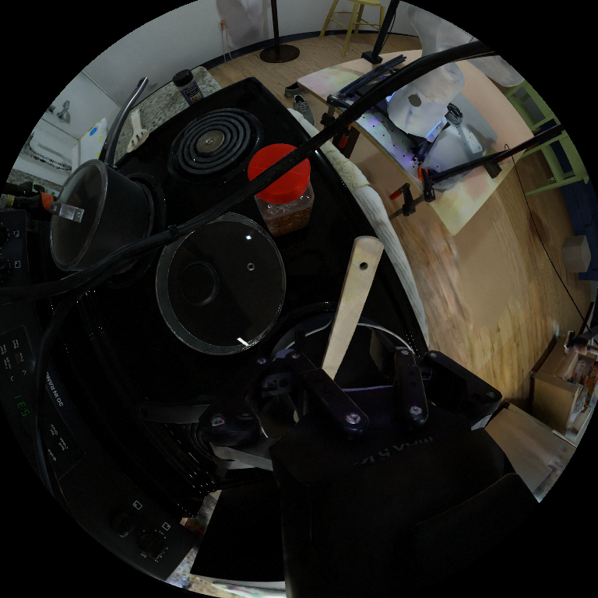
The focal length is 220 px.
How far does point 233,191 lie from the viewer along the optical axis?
1.009ft

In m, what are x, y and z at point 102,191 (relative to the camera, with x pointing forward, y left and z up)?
(0.177, 0.259, 0.142)

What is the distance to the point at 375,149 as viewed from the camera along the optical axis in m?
1.155

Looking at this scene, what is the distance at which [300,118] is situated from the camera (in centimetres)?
35.1

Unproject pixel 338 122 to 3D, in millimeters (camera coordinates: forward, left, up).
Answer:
(77, -18, 82)

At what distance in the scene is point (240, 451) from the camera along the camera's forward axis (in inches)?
2.51

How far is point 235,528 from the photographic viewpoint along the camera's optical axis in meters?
0.259

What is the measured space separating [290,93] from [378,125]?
3.925ft

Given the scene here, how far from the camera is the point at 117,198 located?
0.205 meters

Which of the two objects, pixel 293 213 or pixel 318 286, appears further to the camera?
pixel 318 286

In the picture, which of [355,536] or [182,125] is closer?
[355,536]

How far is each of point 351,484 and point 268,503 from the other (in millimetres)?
497

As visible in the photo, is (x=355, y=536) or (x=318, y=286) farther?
(x=318, y=286)

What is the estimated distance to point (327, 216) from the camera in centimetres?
31.1

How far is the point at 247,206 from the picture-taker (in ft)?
1.018

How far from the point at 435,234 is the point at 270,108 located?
1325 millimetres

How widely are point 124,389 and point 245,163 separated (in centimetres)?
48.8
